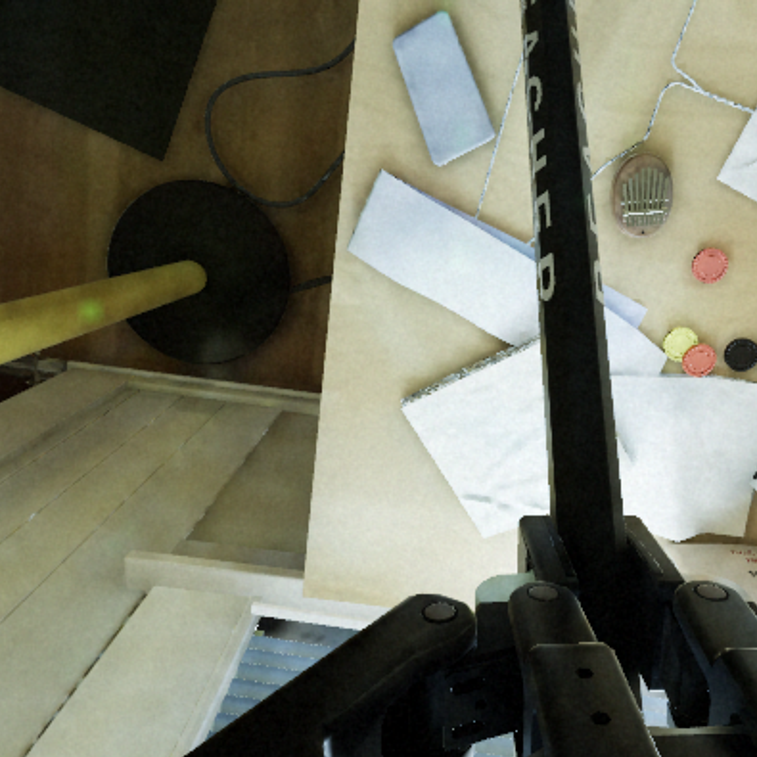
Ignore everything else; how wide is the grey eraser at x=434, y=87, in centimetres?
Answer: Looks like 5.6 cm.
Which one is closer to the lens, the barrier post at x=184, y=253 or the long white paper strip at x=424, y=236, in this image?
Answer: That would be the long white paper strip.
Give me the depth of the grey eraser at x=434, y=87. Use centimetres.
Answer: It's about 59.8 cm away.
